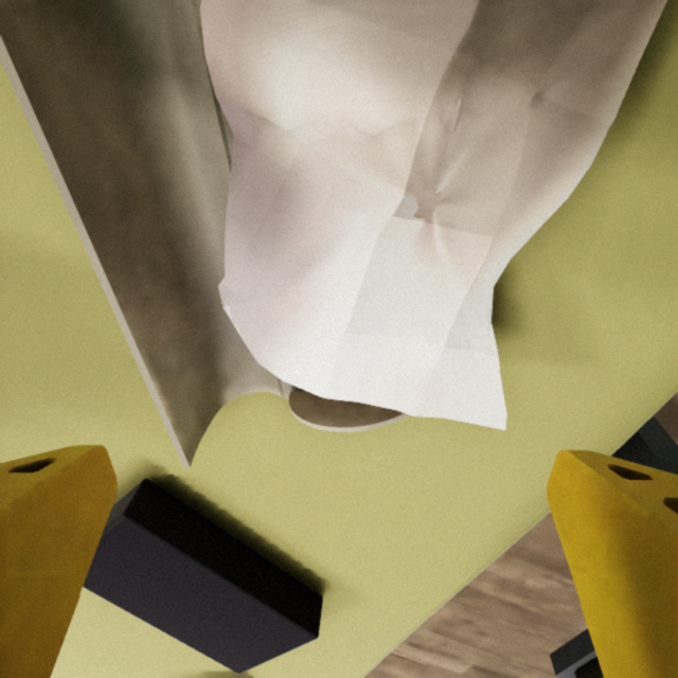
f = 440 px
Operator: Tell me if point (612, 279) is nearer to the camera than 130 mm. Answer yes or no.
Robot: no
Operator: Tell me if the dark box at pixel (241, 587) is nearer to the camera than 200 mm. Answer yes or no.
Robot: no
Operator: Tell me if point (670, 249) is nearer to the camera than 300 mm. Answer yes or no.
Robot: yes
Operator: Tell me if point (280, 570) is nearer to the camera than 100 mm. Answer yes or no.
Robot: no
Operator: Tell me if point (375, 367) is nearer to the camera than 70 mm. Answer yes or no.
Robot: no
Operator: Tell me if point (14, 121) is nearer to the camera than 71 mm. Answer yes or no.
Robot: no
